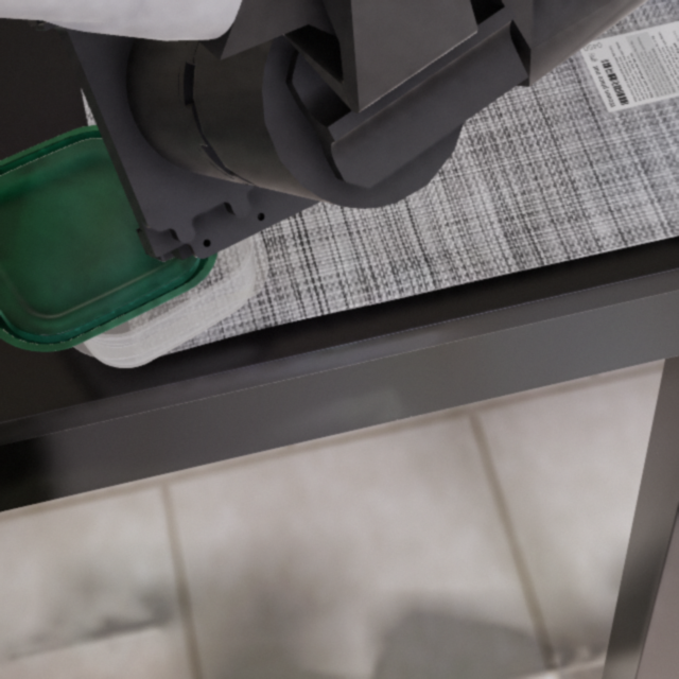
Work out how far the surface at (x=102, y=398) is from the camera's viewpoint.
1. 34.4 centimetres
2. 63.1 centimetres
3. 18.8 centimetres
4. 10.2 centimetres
2

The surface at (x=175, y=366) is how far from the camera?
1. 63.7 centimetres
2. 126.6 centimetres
1

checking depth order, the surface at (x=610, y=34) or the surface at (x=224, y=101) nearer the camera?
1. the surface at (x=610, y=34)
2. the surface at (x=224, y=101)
2

